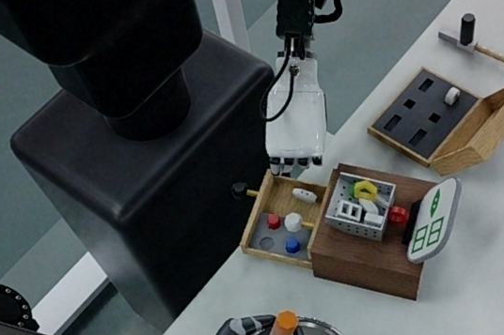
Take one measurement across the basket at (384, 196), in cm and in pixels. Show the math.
Real span ≈ 10.7 cm
Edge pixels: (331, 198), (408, 218)
Apparent span = sqrt((408 - 331)^2 + (218 - 198)^2) = 80 px
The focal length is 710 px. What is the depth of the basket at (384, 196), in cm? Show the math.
Distance = focal length * real span / apparent span = 710 * 10.7 / 80 = 95.0 cm
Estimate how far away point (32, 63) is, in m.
2.41
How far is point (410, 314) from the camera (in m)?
1.01
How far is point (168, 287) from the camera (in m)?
1.36
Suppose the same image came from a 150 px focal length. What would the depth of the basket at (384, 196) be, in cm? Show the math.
Distance = focal length * real span / apparent span = 150 * 10.7 / 80 = 20.1 cm
